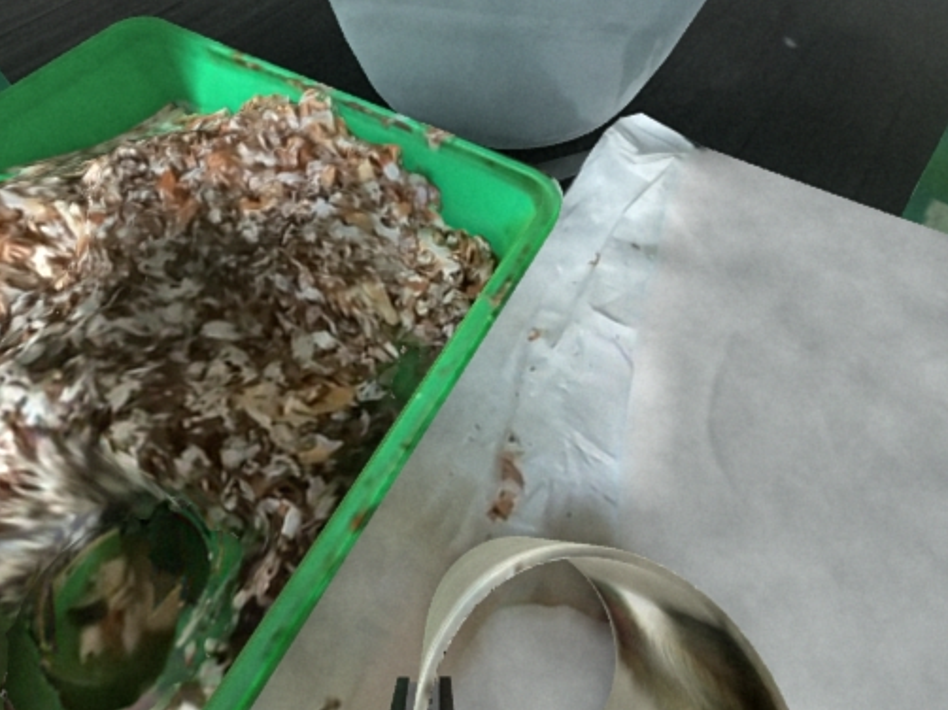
[request] Determine the axial distance between the fingertips and the green tray near (57, 104). Measure in millimetres. Digits only.
[reply] 123
[request] What lateral correction lines the TCP up with the green tray near (57, 104) in millimetres?
[reply] 271 left
[request] As viewed from the wrist camera, by how much is the green tray near (57, 104) above or below the gripper's line in millimetres?
[reply] 316 up
